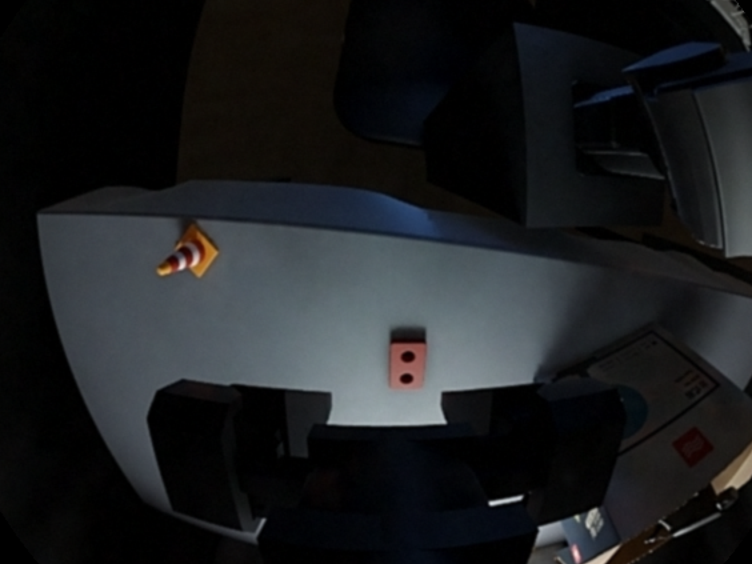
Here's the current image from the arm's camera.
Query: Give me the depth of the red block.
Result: around 21.3 centimetres
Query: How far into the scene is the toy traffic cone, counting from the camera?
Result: around 18.7 centimetres
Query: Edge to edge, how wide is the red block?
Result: around 2.6 centimetres
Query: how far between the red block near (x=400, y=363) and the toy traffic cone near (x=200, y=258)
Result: around 15.9 centimetres
